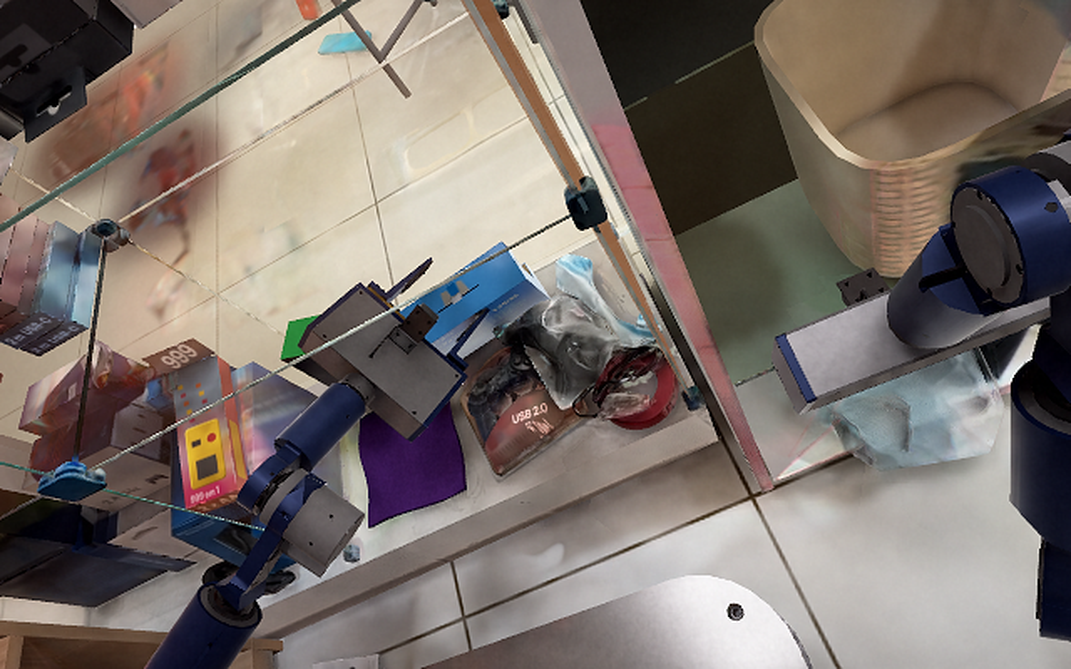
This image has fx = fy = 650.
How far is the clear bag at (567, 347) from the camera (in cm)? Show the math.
Real size ≈ 13.1 cm
Edge pixels: (532, 308), (597, 380)
Size in pixels = √((597 - 532)² + (380 - 308)²) = 97 px
Depth = focal length · real size / size in pixels = 650 · 13.1 / 97 = 87.8 cm
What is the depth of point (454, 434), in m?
0.903
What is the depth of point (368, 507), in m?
0.907
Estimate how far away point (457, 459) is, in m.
0.882
